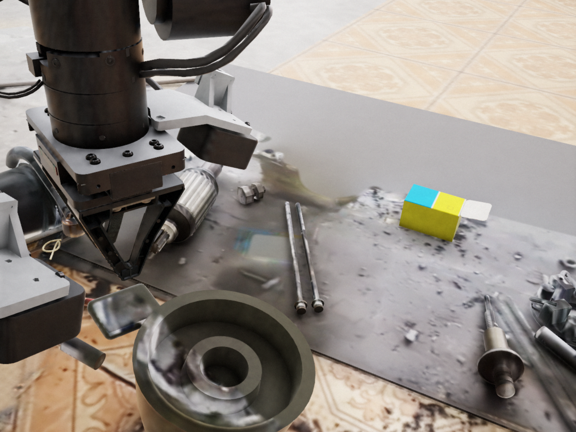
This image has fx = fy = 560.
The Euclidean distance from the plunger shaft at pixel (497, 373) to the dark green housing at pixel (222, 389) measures 24 cm.
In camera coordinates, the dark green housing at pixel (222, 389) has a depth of 39 cm.
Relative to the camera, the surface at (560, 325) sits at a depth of 55 cm.
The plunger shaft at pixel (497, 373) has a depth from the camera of 47 cm.
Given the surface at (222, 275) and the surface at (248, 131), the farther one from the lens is the surface at (222, 275).
